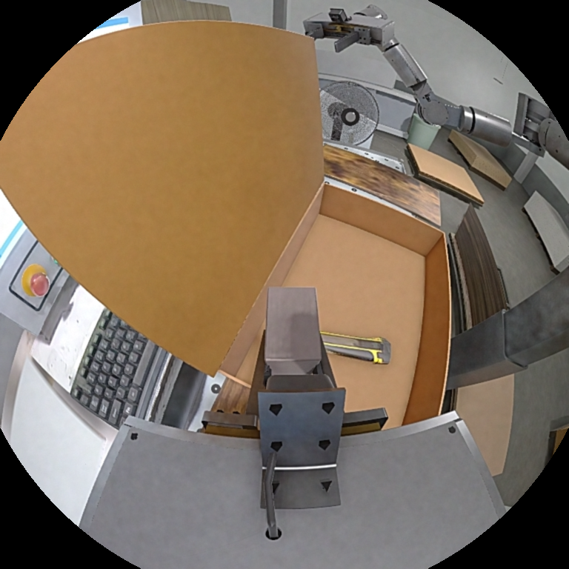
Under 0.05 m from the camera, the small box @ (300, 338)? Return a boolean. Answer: False
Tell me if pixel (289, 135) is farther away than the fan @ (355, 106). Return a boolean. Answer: False
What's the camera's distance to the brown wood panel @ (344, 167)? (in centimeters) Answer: The brown wood panel @ (344, 167) sits about 74.9 cm away.
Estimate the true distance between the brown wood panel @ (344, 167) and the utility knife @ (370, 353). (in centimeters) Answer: They're about 72.9 cm apart.
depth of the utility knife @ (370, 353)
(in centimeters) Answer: 28.4 cm.
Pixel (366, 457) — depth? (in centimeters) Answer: 6.3 cm or so.
